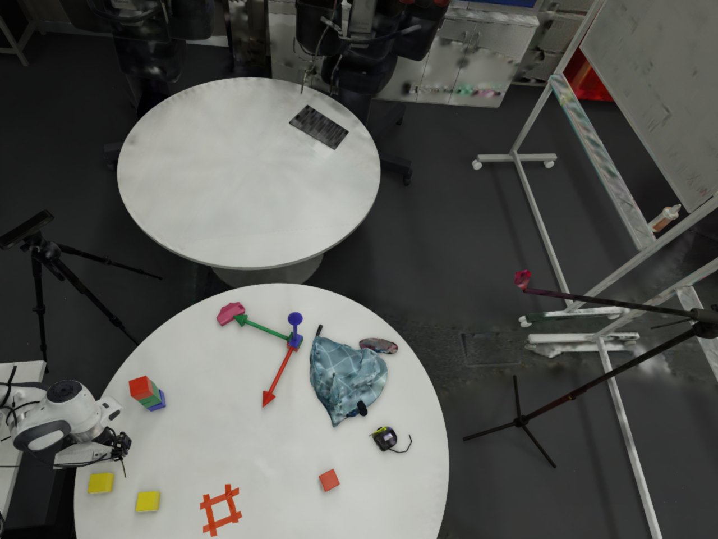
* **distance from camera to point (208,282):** 2.49 m
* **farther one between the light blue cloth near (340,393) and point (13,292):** point (13,292)
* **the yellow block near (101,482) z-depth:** 1.27 m
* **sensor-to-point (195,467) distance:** 1.36 m
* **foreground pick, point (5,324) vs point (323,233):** point (323,233)
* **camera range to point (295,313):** 1.36 m
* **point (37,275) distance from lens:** 1.55 m
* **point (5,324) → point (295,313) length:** 1.87 m
